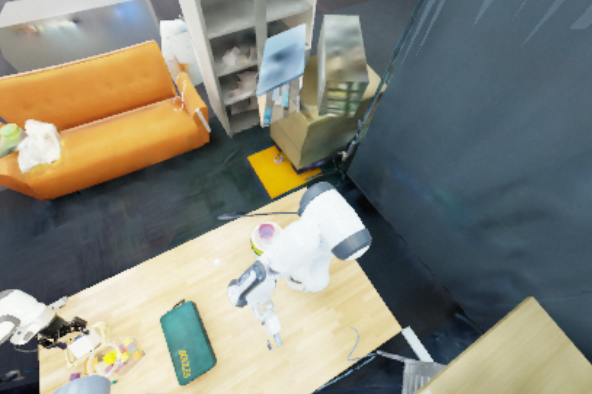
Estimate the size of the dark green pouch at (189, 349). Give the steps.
True span: about 31.4 cm
Edges: (175, 305), (199, 376)
Apparent span = sqrt((199 - 175)^2 + (376 - 305)^2) = 75 px
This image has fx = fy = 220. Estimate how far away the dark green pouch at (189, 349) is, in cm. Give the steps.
Distance = focal length * true span / apparent span = 220 * 31.4 / 75 = 92.1 cm
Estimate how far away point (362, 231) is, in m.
0.513
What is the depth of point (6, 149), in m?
1.762
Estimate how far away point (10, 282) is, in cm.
185.6
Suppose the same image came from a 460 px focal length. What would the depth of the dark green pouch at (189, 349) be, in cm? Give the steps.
Distance = focal length * true span / apparent span = 460 * 31.4 / 75 = 192.6 cm
